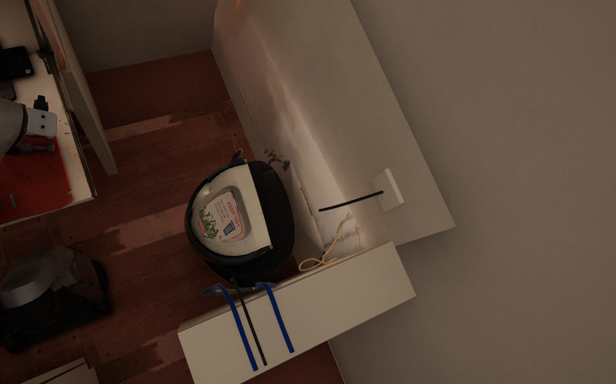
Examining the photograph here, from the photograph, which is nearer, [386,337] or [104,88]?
[386,337]

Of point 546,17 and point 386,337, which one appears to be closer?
point 546,17

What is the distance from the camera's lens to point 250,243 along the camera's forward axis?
1.194 m

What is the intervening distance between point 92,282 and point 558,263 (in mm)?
1223

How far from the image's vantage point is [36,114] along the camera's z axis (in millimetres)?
753

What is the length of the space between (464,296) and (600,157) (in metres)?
0.397

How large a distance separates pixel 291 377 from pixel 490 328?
1060 mm

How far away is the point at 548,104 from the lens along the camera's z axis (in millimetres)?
522

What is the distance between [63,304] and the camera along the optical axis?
1.478m

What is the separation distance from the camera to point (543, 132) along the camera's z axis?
540 millimetres

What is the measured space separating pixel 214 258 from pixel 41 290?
1.524 ft

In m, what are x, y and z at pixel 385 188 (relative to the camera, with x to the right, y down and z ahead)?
(0.166, -0.007, 0.911)

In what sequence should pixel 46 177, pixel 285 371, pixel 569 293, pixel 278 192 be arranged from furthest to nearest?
pixel 285 371, pixel 278 192, pixel 46 177, pixel 569 293

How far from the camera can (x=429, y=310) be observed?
0.928 meters

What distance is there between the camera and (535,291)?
637 mm

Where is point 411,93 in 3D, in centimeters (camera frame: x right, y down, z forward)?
(18.5, -17.6, 75.2)

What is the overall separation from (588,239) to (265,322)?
0.582 metres

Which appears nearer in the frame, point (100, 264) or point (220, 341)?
point (220, 341)

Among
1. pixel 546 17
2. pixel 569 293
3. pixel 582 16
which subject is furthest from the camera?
pixel 569 293

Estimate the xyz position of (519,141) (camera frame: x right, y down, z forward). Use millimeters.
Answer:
(291, -69, 578)

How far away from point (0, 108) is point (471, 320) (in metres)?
0.821

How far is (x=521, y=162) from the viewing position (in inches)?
23.08

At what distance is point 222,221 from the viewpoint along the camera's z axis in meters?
1.251
